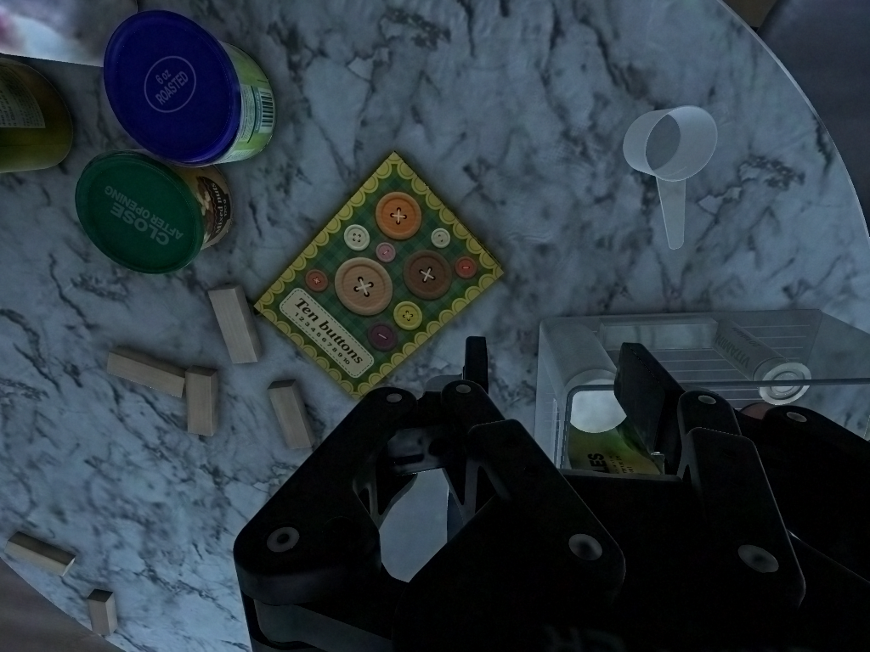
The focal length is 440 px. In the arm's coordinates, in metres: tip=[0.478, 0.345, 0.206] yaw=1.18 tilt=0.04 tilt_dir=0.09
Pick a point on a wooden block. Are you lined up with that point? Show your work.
Wooden block: pixel (293, 415)
Going straight down, the gripper lands at: (498, 231)
Error right in the image ≈ -0.196 m
Error up in the image ≈ -0.187 m
Image right, in the arm's axes = (cos(yaw), sin(yaw)) = (cos(1.18), sin(1.18)) = (0.381, 0.925)
Image up, in the arm's axes = (-sin(yaw), cos(yaw)) = (-0.925, 0.381)
Move = error right · image right + error up · image up = -0.196 · (0.381, 0.925) + (-0.187) · (-0.925, 0.381) = (0.098, -0.253) m
Target = tip + move = (0.478, 0.345) + (0.098, -0.253) = (0.576, 0.092) m
Length of the move = √(0.098² + (-0.253)²) = 0.271 m
Lined up (within 0.02 m)? 0.271 ≥ 0.02, so no
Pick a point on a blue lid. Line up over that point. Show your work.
Blue lid: pixel (154, 59)
Going straight down, the gripper lands at: (498, 231)
Error right in the image ≈ -0.229 m
Error up in the image ≈ 0.119 m
Image right, in the arm's axes = (cos(yaw), sin(yaw)) = (cos(1.18), sin(1.18)) = (0.381, 0.925)
Image up, in the arm's axes = (-sin(yaw), cos(yaw)) = (-0.925, 0.381)
Move = error right · image right + error up · image up = -0.229 · (0.381, 0.925) + 0.119 · (-0.925, 0.381) = (-0.197, -0.166) m
Target = tip + move = (0.478, 0.345) + (-0.197, -0.166) = (0.281, 0.179) m
Length of the move = √((-0.197)² + (-0.166)²) = 0.258 m
Lined up before the move (within 0.02 m)? 0.258 ≥ 0.02, so no
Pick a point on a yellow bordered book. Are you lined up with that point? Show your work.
Yellow bordered book: pixel (346, 300)
Going straight down, the gripper lands at: (498, 231)
Error right in the image ≈ -0.133 m
Error up in the image ≈ -0.062 m
Image right, in the arm's axes = (cos(yaw), sin(yaw)) = (cos(1.18), sin(1.18)) = (0.381, 0.925)
Image up, in the arm's axes = (-sin(yaw), cos(yaw)) = (-0.925, 0.381)
Move = error right · image right + error up · image up = -0.133 · (0.381, 0.925) + (-0.062) · (-0.925, 0.381) = (0.007, -0.147) m
Target = tip + move = (0.478, 0.345) + (0.007, -0.147) = (0.485, 0.198) m
Length of the move = √(0.007² + (-0.147)²) = 0.147 m
Lined up (within 0.02 m)? 0.147 ≥ 0.02, so no
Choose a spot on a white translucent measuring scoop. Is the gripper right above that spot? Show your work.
White translucent measuring scoop: pixel (663, 142)
Going straight down, the gripper lands at: (498, 231)
Error right in the image ≈ 0.123 m
Error up in the image ≈ 0.071 m
Image right, in the arm's axes = (cos(yaw), sin(yaw)) = (cos(1.18), sin(1.18)) = (0.381, 0.925)
Image up, in the arm's axes = (-sin(yaw), cos(yaw)) = (-0.925, 0.381)
Move = error right · image right + error up · image up = 0.123 · (0.381, 0.925) + 0.071 · (-0.925, 0.381) = (-0.019, 0.141) m
Target = tip + move = (0.478, 0.345) + (-0.019, 0.141) = (0.459, 0.486) m
Length of the move = √((-0.019)² + 0.141²) = 0.142 m
Lined up (within 0.02 m)? 0.142 ≥ 0.02, so no
